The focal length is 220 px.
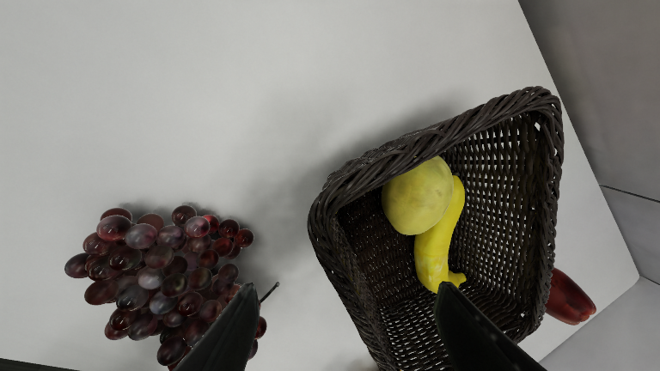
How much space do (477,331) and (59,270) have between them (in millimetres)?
325

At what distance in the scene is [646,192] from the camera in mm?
294

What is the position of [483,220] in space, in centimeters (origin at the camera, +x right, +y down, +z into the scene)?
(16.9, 3.8, 24.2)

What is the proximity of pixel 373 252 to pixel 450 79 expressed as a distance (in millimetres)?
206

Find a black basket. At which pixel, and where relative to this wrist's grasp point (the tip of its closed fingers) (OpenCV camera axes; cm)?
(528, 277), offset (20.2, 4.6, 12.8)

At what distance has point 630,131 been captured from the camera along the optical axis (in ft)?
0.812

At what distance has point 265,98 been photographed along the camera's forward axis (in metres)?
0.187

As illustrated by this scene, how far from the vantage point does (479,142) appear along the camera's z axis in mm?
198

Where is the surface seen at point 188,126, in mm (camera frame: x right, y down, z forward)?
(-117, -49, 182)

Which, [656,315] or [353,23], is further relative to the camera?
[656,315]

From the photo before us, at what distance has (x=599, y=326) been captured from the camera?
20.18 inches

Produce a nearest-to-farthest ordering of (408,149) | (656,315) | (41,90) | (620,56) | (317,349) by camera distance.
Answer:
(408,149)
(41,90)
(620,56)
(317,349)
(656,315)

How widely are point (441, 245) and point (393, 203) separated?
9.3 cm

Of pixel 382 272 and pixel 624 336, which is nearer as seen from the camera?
pixel 382 272

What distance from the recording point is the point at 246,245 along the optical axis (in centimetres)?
21.7

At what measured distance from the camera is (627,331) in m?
0.481

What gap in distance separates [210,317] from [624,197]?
0.569m

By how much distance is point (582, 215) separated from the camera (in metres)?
0.358
